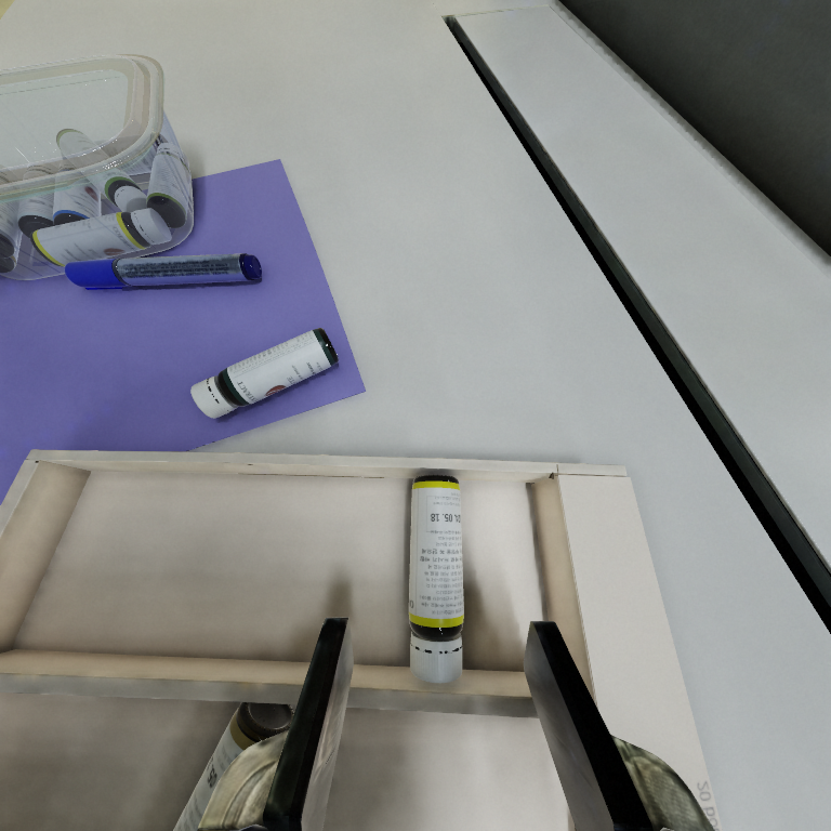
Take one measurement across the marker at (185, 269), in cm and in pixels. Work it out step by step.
Actual span ≈ 9.6 cm
Edges: (114, 273), (260, 266)
Span in the image = √((260 − 114)² + (273 − 266)²) = 146 px
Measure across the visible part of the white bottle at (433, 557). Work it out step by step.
Actual span ≈ 2.3 cm
Edges: (410, 557), (462, 557)
Span in the image = 462 − 410 = 52 px
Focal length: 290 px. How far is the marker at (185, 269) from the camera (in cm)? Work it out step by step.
Depth = focal length × actual span ÷ span in the image = 290 × 9.6 ÷ 146 = 19.1 cm
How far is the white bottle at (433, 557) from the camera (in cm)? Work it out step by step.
Depth = focal length × actual span ÷ span in the image = 290 × 2.3 ÷ 52 = 12.8 cm
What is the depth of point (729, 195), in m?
0.249
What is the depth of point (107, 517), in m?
0.151
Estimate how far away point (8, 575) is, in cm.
12.8
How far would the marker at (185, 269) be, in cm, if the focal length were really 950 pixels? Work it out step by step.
Depth = focal length × actual span ÷ span in the image = 950 × 9.6 ÷ 146 = 62.5 cm
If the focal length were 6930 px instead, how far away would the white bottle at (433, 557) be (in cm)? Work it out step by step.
Depth = focal length × actual span ÷ span in the image = 6930 × 2.3 ÷ 52 = 306.5 cm
